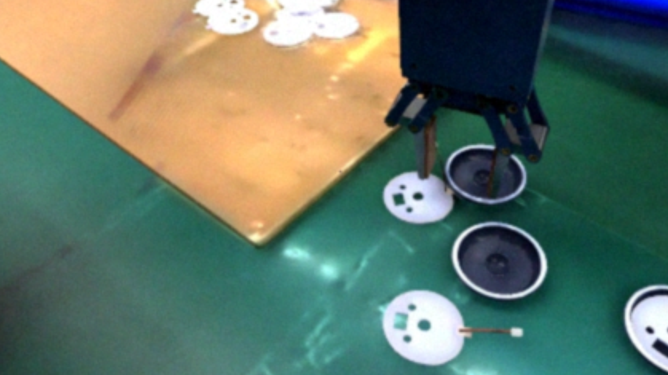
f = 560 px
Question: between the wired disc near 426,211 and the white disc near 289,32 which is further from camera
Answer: the white disc

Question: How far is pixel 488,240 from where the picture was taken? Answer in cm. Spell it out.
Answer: forty-two centimetres

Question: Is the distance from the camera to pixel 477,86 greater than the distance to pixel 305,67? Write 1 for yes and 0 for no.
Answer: 0

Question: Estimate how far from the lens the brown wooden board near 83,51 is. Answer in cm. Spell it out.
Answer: sixty-one centimetres

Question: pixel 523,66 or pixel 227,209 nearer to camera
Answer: pixel 523,66

